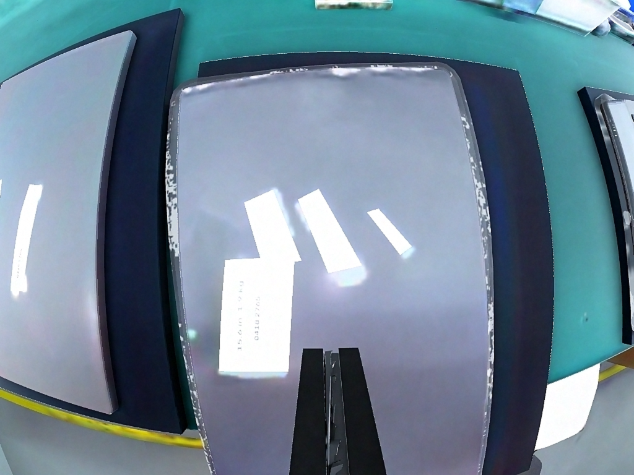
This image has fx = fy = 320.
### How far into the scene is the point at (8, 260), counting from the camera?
21.4 centimetres

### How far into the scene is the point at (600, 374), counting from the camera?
94.9 centimetres

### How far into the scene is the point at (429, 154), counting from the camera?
21.3 centimetres

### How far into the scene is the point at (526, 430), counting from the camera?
21.5 centimetres

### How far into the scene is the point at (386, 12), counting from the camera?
26.2 centimetres

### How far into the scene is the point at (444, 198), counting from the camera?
21.1 centimetres

